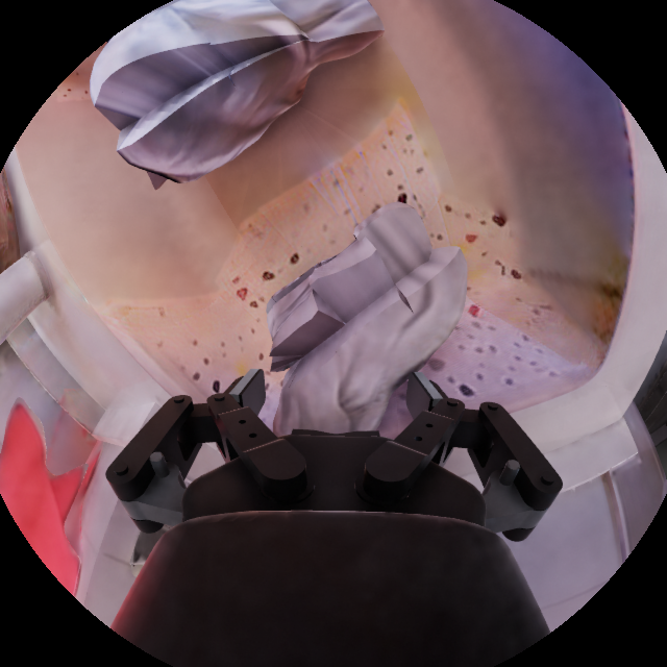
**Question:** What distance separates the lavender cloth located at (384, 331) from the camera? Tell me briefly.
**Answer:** Around 128 mm.

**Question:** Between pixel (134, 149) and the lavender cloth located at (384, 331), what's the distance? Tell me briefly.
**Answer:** approx 148 mm

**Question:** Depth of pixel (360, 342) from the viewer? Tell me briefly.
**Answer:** 131 mm or so.

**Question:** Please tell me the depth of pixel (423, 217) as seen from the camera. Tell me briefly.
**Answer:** Depth: 177 mm.

